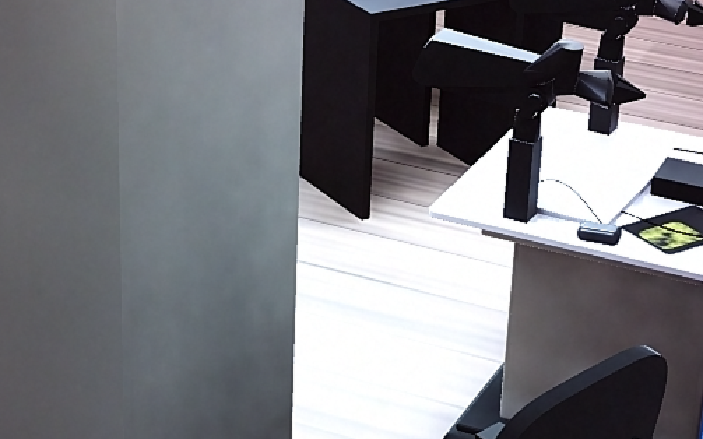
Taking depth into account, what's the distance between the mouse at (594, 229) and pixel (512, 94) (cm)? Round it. 36 centimetres.
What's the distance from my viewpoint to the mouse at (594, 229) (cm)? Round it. 410 centimetres.
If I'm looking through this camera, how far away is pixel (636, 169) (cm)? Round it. 450 centimetres.
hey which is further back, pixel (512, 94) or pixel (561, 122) Pixel (561, 122).
